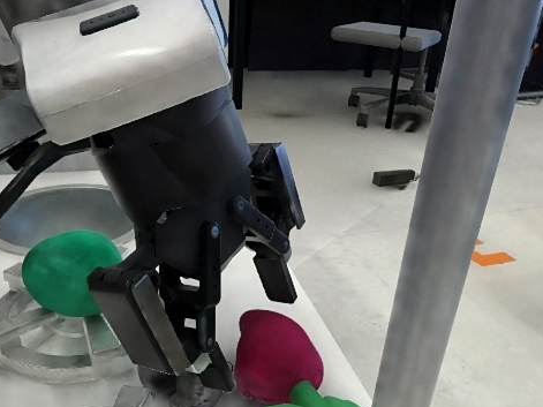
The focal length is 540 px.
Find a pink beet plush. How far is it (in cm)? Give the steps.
Pixel: (279, 351)
Edge pixels: (261, 402), (321, 358)
Size in pixels = √((321 − 261)² + (402 − 358)²) = 74 px
Physical size ≈ 4.7 cm
Distance from the camera = focal length × physical size / size in pixels = 540 × 4.7 / 74 = 34.3 cm
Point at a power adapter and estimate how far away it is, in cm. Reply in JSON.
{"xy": [399, 175], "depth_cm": 192.8}
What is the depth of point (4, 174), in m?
0.63
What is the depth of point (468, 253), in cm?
19.7
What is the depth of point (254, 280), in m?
0.47
